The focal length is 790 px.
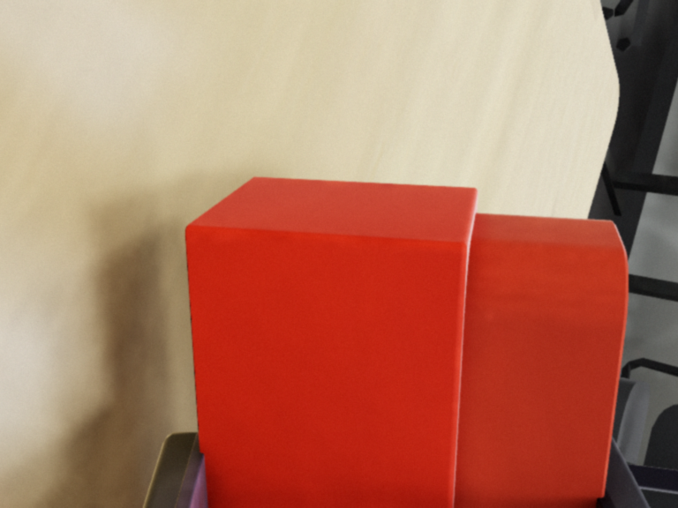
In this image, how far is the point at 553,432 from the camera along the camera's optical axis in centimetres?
10.7

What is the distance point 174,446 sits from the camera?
4.74 inches

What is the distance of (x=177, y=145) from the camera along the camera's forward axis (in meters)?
0.14

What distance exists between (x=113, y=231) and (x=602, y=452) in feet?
0.28

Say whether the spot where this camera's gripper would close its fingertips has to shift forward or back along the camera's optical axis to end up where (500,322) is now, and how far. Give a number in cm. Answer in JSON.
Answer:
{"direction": "back", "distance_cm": 2.9}

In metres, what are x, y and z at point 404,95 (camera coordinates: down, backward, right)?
(-0.042, -0.210, 0.018)

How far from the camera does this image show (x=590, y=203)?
39.1 cm

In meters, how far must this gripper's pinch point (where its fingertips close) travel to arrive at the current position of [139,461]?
0.05

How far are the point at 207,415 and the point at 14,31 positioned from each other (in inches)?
2.42

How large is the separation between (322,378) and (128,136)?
2.13 inches

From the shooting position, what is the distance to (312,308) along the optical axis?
0.350 feet

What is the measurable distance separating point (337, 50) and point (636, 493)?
114mm

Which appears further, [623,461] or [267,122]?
[267,122]

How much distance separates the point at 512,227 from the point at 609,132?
1.025 ft

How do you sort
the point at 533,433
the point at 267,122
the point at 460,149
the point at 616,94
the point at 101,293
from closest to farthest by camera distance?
the point at 533,433
the point at 101,293
the point at 267,122
the point at 460,149
the point at 616,94

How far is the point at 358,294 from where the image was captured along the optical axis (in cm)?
10.5

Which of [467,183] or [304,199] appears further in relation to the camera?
[467,183]

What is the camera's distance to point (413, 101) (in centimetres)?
21.5

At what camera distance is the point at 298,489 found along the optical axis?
117 millimetres

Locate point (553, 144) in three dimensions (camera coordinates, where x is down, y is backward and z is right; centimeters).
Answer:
(-4.5, -32.6, 8.9)

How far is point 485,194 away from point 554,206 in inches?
3.25

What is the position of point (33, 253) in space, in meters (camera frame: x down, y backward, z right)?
(0.000, -0.120, -0.047)

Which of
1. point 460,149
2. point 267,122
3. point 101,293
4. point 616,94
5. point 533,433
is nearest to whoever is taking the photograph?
point 533,433

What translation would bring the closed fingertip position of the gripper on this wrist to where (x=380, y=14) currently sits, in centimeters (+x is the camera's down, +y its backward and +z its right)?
(-9.6, -6.1, 0.3)

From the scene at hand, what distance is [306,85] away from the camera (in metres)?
0.17

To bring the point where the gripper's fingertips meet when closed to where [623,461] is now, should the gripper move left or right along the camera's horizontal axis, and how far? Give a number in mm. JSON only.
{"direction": "right", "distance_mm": 35}

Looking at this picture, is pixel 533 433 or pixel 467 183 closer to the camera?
pixel 533 433
